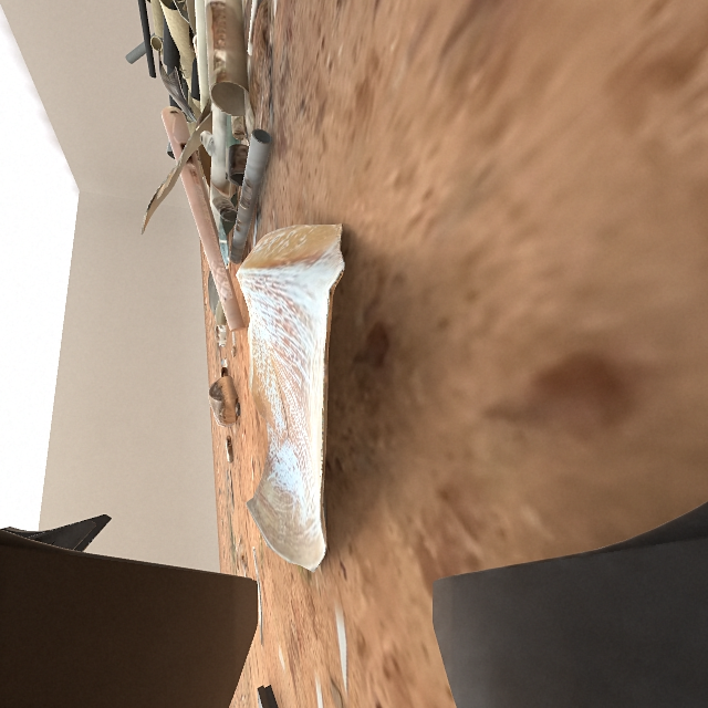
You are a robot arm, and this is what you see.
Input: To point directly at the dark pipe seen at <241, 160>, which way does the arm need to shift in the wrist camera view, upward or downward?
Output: up
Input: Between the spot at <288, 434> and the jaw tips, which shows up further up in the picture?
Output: the spot at <288, 434>
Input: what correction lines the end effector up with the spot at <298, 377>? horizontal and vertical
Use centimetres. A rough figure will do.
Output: 3 cm left / 4 cm up
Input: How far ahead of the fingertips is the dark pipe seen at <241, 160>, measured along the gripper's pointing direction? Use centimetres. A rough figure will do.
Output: 30 cm
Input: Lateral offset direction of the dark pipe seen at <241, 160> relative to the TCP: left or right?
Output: left
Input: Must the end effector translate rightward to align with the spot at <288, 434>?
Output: nope
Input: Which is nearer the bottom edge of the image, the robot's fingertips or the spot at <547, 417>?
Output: the robot's fingertips
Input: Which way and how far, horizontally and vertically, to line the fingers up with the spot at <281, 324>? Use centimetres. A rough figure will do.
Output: 4 cm left / 8 cm up
